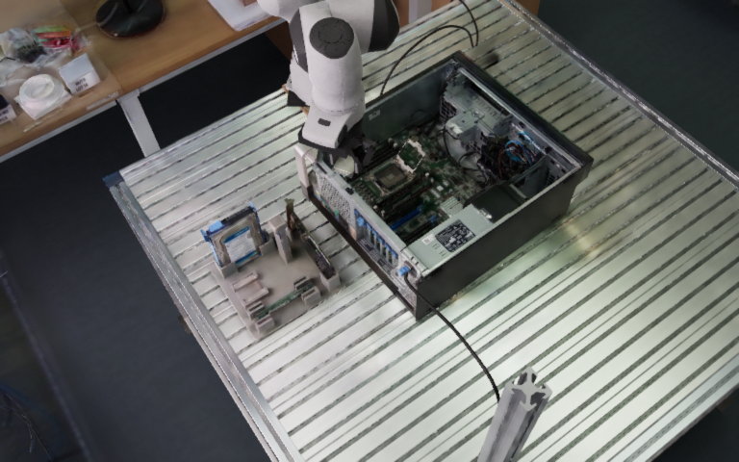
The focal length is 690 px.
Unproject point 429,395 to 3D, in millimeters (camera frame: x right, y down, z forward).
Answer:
(115, 315, 1332)

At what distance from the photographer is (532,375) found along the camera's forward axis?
818 millimetres

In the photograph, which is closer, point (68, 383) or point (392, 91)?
point (392, 91)

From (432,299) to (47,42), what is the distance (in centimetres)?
139.4

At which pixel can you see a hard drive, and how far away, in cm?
(233, 237), 140.0 cm

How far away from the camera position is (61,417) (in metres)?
2.191

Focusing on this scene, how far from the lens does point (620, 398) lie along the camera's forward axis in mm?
1316

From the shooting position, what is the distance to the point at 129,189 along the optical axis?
1630 mm

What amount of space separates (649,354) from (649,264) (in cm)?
20.4

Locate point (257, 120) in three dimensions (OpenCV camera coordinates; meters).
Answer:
(-0.283, -0.278, 1.750)

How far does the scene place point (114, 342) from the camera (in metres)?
2.327

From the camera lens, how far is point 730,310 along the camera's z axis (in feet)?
4.623

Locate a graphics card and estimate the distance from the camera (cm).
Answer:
(314, 245), 142.7 cm

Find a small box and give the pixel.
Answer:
(76,71)

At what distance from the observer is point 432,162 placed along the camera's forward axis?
161.3cm

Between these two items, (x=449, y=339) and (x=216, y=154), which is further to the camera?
(x=216, y=154)

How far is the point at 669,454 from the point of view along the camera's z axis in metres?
2.069

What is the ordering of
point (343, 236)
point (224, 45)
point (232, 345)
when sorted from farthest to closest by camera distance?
point (224, 45) > point (343, 236) > point (232, 345)

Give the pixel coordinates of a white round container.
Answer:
[44, 86]

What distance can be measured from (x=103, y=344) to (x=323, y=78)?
1.610m

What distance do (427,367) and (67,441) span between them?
4.477ft
